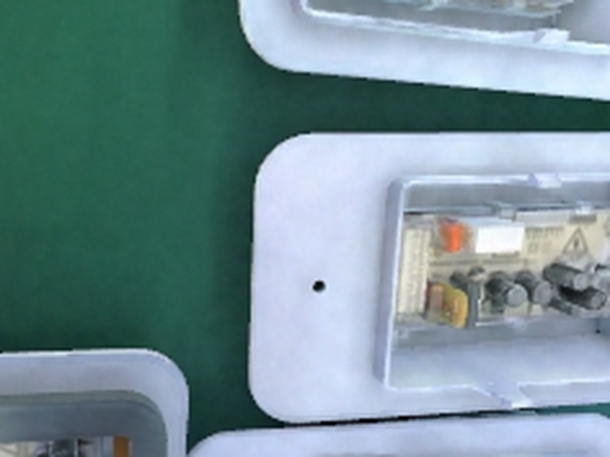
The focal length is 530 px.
- depth from camera for the white housing @ (505, 324)
I need it in cm. No need to be exact.
- 24 cm.
- How far from the camera would you say the spot at (507, 107) is, in cm? No need to be exact.
- 23 cm.
- what is distance of the spot at (557, 432) to the camera
I need it in cm. No need to be exact.
- 24 cm.
- I want to know how far the white housing @ (505, 324) is from the spot at (174, 277). I need it in cm. No need to be exact.
- 14 cm.
